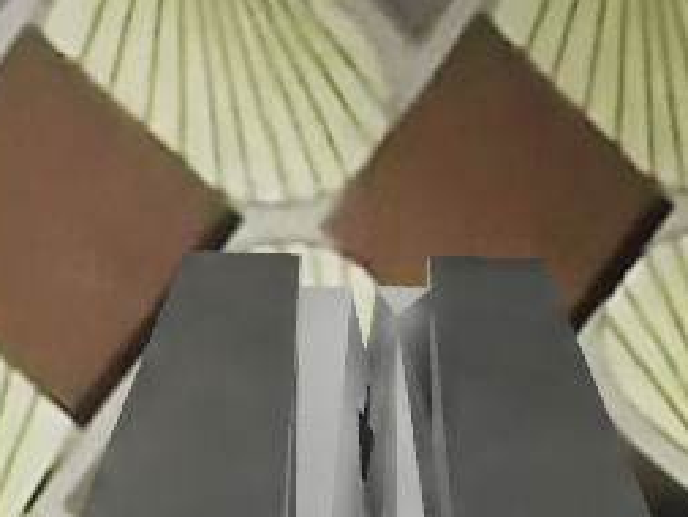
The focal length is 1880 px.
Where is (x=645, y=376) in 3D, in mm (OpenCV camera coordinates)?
(171, 67, 1063)

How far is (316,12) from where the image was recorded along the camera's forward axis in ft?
3.35

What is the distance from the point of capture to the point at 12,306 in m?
1.03

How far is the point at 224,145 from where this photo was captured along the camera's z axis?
40.41 inches

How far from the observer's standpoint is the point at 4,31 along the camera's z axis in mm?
1009

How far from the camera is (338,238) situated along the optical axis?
1.04 metres

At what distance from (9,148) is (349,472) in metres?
0.98

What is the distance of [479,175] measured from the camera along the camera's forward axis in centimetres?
103.9

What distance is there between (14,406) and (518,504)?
39.53 inches

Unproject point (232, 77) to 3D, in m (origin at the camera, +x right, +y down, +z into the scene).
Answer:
(-0.060, -0.097, 1.022)

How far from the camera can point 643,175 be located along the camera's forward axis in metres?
1.05

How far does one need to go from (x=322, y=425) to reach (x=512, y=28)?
983 mm

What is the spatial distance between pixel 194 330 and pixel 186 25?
0.96 metres

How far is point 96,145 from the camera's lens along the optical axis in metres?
1.02

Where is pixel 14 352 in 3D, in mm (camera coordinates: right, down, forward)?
(-181, 52, 1034)

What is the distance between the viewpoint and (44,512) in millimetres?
1048
